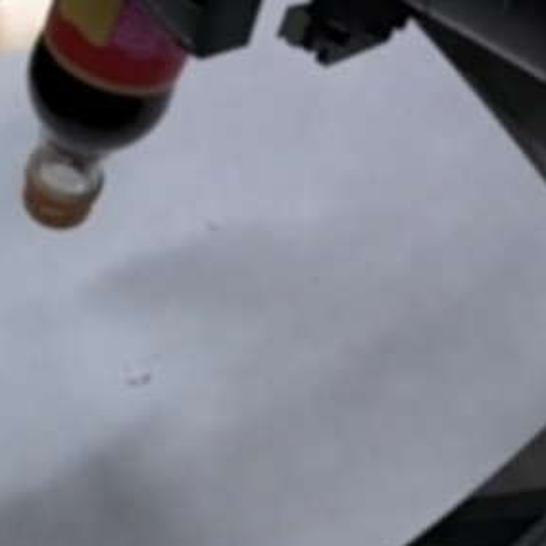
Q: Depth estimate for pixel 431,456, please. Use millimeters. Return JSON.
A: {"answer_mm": 384}
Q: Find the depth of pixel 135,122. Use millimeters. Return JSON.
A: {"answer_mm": 213}
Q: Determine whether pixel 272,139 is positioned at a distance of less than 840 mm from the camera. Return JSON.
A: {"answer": true}
